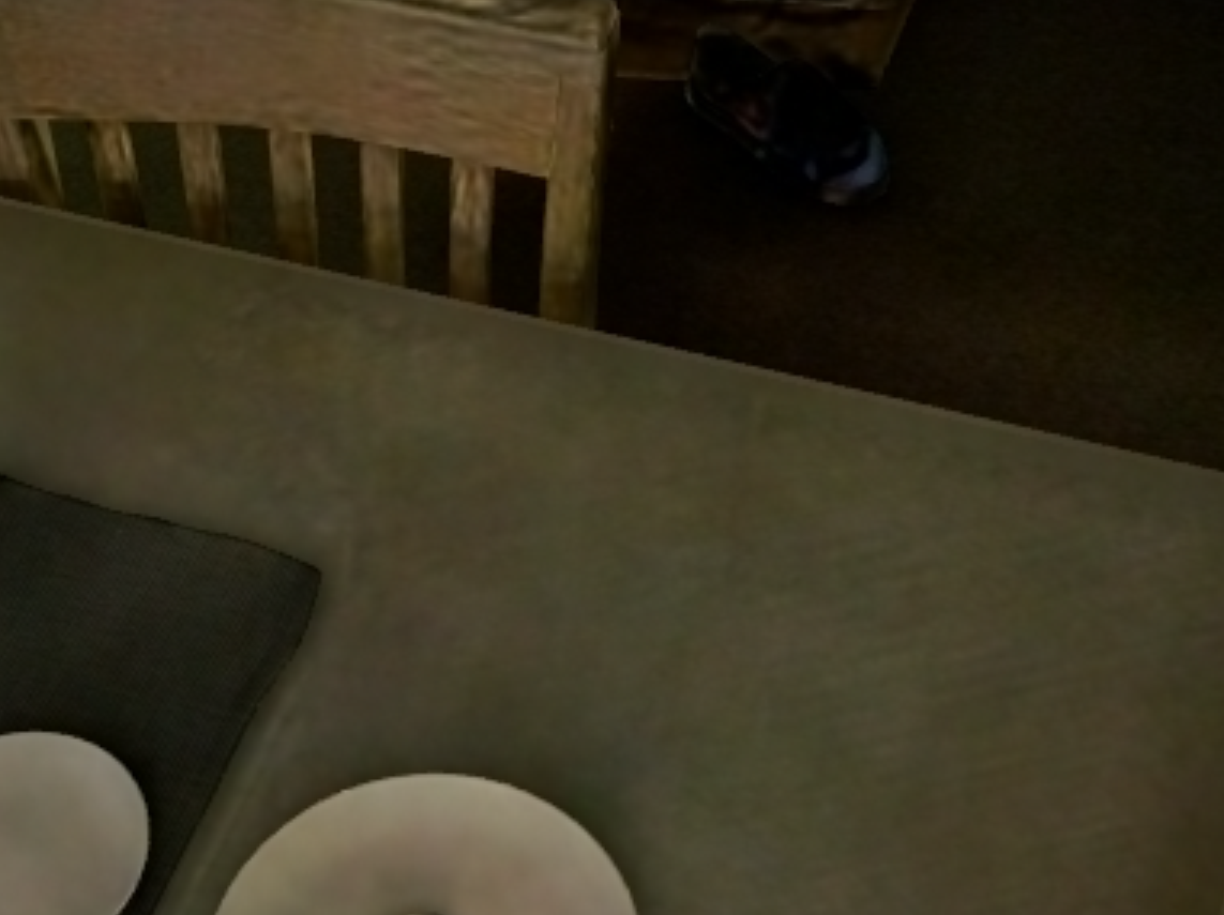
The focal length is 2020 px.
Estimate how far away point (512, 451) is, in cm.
110.6
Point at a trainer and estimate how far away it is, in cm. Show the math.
Pixel: (807, 133)
Endpoints: (694, 41), (886, 192)
Size in pixels = sqrt((886 - 694)^2 + (192 - 41)^2) = 244 px
True size: about 29.5 cm
Depth = focal length * true size / size in pixels = 2020 * 29.5 / 244 = 244.2 cm
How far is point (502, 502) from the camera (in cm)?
108.4
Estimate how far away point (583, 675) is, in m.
1.007
